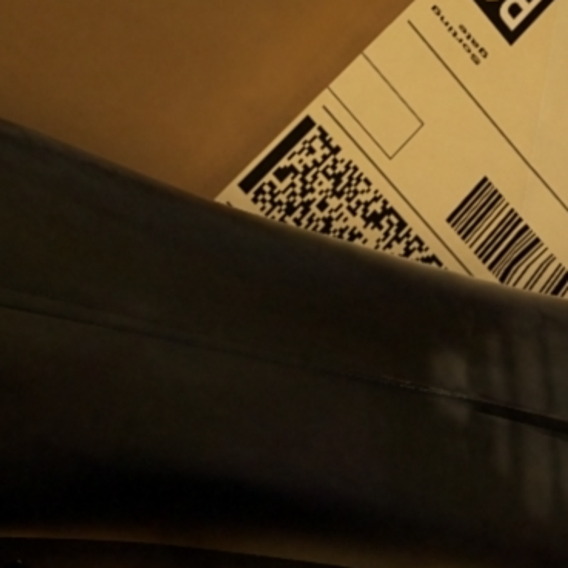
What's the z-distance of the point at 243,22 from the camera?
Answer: As far as I can tell, the point at 243,22 is 251 millimeters from the camera.
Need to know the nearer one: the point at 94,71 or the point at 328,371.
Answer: In the depth comparison of the point at 94,71 and the point at 328,371, the closer one is the point at 328,371.
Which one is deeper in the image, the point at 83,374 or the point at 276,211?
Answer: Depth comparison of the point at 276,211 and the point at 83,374: the farther is the point at 276,211.
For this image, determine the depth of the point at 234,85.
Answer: The point at 234,85 is at a depth of 248 millimeters.
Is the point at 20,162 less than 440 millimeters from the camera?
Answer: yes
